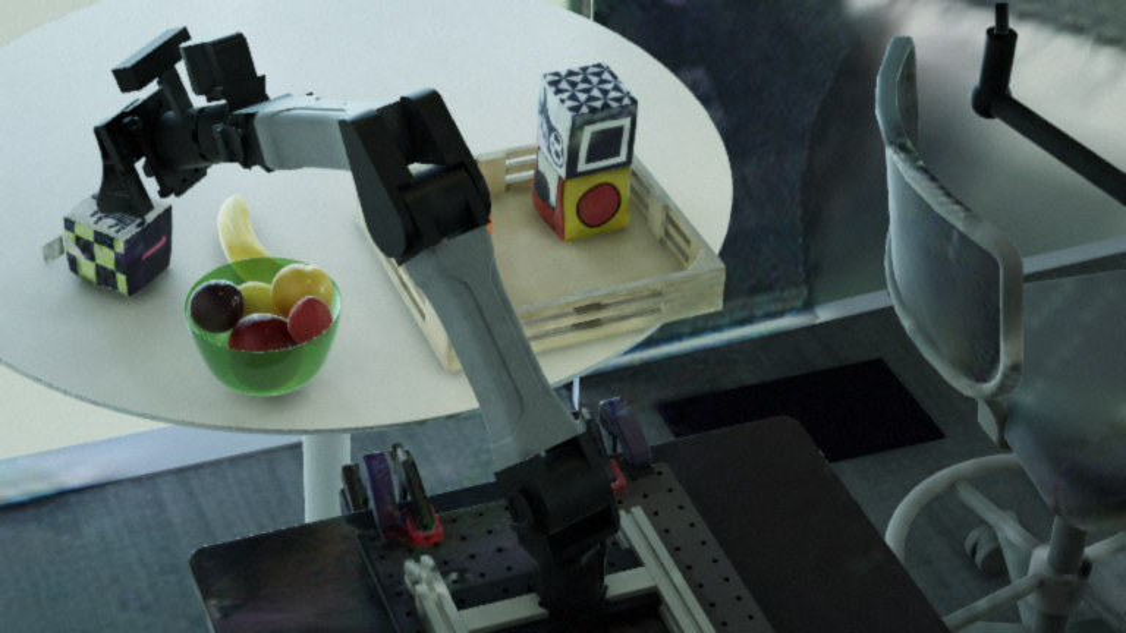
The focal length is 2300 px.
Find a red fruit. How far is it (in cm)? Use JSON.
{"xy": [310, 324], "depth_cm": 215.3}
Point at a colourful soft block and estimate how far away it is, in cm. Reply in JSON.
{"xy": [591, 194], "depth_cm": 240.4}
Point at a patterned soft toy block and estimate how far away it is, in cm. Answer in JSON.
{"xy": [584, 137], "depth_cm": 235.2}
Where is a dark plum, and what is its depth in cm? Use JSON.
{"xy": [223, 299], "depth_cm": 217.4}
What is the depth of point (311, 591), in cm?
202.8
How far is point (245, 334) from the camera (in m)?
2.167
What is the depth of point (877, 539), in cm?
210.6
